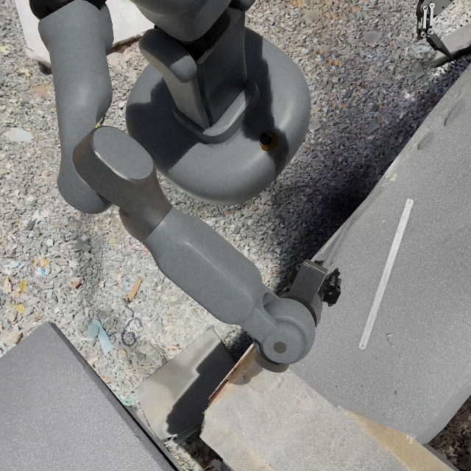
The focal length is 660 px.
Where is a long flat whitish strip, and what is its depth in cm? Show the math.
Position in the image: (381, 283)
Endpoints: (361, 349), (411, 198)
Size in the image = √((411 - 361)² + (349 - 198)²) = 159 px
Physical size ≈ 30.7 cm
Distance = focal length · physical size / size in the image = 660 · 30.7 / 159 = 127.4 cm
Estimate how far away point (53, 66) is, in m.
1.019
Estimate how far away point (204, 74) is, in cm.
157.2
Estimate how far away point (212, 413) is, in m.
1.272
